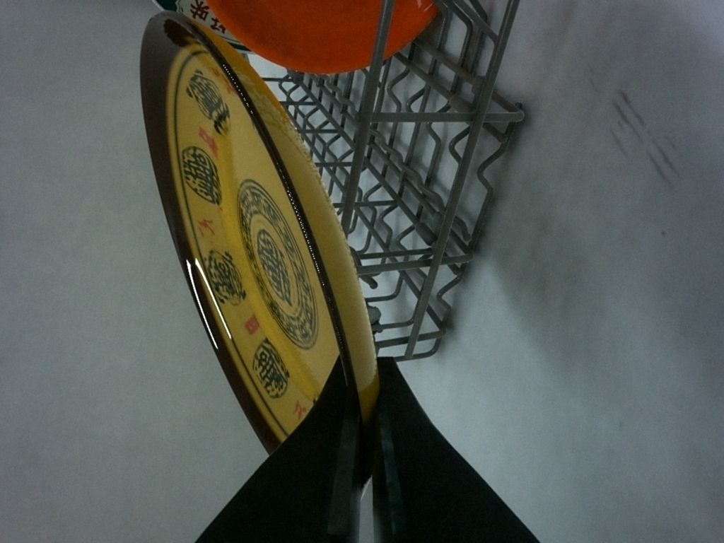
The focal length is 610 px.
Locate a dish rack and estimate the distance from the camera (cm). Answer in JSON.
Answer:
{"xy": [442, 221], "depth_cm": 36.1}

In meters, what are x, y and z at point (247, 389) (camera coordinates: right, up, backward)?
(-0.045, -0.046, -0.239)

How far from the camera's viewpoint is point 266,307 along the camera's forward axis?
217 mm

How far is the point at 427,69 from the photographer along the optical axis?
389 millimetres

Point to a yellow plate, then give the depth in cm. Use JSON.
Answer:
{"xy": [293, 300], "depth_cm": 18.8}

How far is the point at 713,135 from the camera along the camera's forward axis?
21.3cm

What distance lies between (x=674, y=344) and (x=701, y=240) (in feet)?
0.14

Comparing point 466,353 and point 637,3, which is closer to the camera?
point 637,3

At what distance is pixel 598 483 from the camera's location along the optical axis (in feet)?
0.90

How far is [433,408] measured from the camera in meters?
0.41

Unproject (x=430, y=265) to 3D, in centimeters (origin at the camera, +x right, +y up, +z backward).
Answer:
(3.7, 0.3, -32.7)

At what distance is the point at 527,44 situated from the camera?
11.76 inches

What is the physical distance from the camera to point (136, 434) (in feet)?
1.62

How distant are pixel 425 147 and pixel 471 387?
156mm

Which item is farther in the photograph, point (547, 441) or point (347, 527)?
point (547, 441)

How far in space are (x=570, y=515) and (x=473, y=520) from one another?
0.23 meters

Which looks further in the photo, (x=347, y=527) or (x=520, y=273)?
(x=520, y=273)

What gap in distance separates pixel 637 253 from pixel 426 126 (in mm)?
158

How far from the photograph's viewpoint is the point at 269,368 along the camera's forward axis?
0.23 meters
